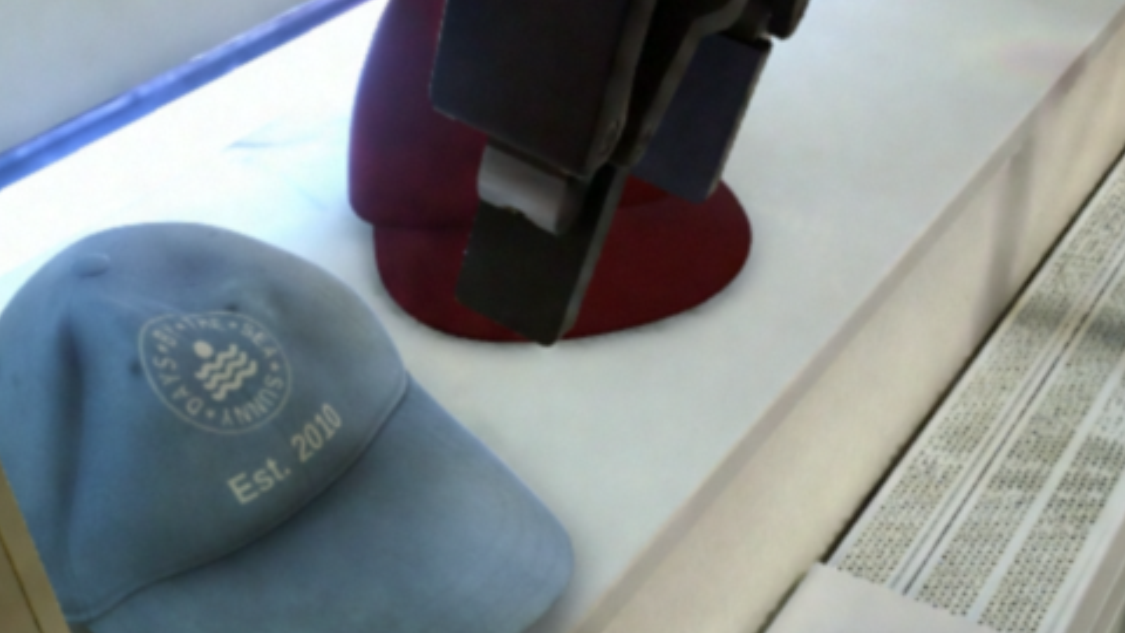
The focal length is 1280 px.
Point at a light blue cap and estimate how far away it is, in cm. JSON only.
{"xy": [205, 498], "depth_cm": 42.4}
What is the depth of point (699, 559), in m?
0.563
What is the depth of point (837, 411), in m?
0.653
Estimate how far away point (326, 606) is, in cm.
40.9
